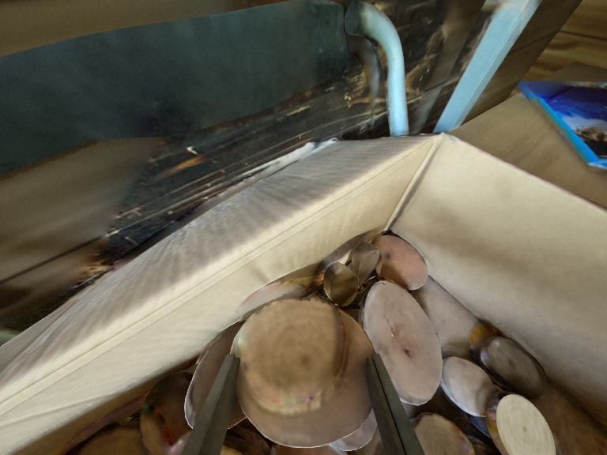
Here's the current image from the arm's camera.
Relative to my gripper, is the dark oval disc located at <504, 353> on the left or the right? Easy: right.
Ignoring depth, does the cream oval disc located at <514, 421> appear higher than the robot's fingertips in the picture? No.
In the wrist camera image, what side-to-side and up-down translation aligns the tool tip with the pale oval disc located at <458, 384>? The offset is 13.1 centimetres to the right and 7.4 centimetres down.
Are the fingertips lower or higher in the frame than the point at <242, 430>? The fingertips are higher in the frame.
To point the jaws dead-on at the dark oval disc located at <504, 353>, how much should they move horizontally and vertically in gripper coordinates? To center the dark oval disc located at <504, 353> on the tool axis, the gripper moves 17.5 centimetres to the right and 5.4 centimetres down.
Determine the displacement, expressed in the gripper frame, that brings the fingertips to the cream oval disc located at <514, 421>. Roughly 15.2 centimetres to the right, 7.3 centimetres down and 1.2 centimetres forward.
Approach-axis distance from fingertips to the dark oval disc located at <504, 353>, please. About 4.9 centimetres, forward only.
